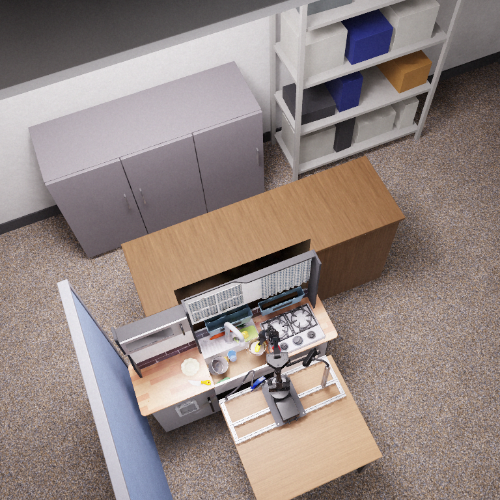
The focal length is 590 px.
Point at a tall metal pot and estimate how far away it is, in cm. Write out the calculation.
Location: (222, 364)
Edge pixels: (209, 370), (227, 361)
Apparent size = √((227 − 209)² + (370 − 361)²) = 20 px
Actual size ≈ 10.6 cm
Distance = focal length × actual size / apparent size = 590 × 10.6 / 20 = 312.7 cm
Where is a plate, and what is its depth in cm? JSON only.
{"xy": [193, 364], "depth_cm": 308.6}
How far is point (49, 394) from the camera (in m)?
3.582
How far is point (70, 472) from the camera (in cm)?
336.0
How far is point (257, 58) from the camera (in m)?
3.728
